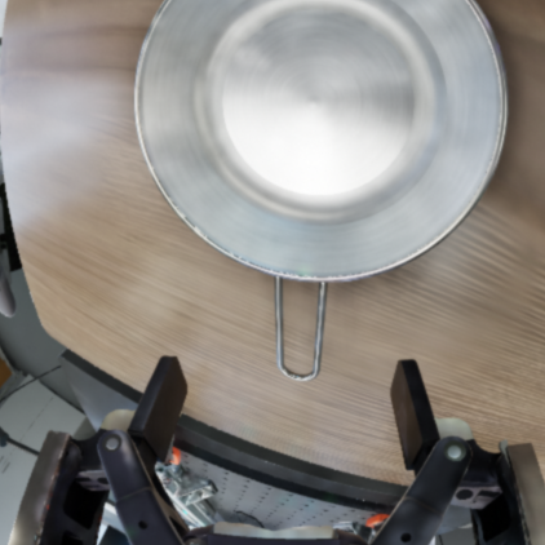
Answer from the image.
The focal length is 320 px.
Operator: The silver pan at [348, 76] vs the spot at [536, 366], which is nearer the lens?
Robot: silver pan at [348, 76]
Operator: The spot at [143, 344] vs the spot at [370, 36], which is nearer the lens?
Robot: spot at [370, 36]
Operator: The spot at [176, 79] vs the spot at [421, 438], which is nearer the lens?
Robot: spot at [421, 438]
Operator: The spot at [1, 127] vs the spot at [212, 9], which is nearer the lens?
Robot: spot at [212, 9]
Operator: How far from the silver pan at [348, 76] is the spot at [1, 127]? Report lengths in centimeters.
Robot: 25.7
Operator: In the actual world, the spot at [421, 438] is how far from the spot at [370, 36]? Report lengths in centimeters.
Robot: 13.8
